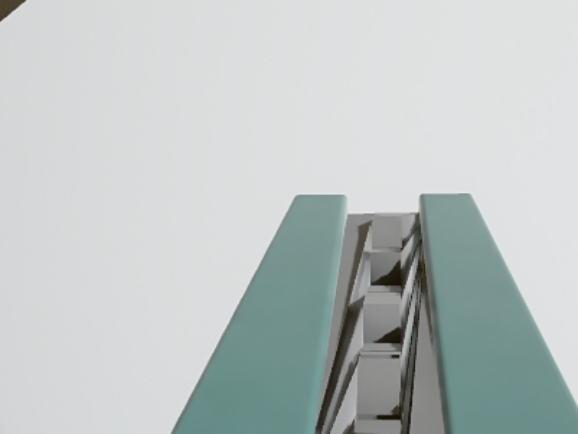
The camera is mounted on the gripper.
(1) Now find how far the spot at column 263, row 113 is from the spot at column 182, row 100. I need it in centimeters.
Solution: around 1.7 cm
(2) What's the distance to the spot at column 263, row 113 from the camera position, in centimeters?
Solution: around 19.0 cm
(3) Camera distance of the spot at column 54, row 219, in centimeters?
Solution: around 20.3 cm
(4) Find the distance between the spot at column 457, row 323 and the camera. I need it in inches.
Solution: around 1.9 in
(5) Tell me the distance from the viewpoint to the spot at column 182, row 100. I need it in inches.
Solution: around 7.7 in
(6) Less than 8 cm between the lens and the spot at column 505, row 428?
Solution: yes
